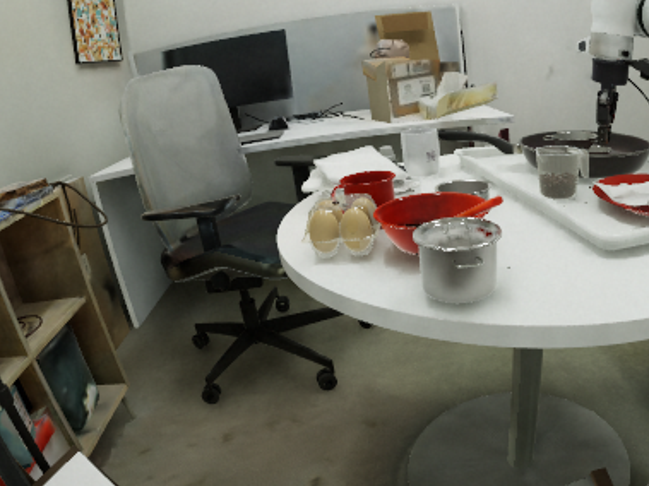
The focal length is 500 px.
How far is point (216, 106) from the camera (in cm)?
172.2
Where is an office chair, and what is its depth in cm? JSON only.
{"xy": [178, 173], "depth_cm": 159.4}
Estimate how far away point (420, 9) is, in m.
2.353
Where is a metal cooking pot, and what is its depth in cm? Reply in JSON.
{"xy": [444, 269], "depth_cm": 52.4}
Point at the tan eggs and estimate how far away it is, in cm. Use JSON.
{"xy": [333, 230], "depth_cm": 67.4}
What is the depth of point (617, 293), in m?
0.517
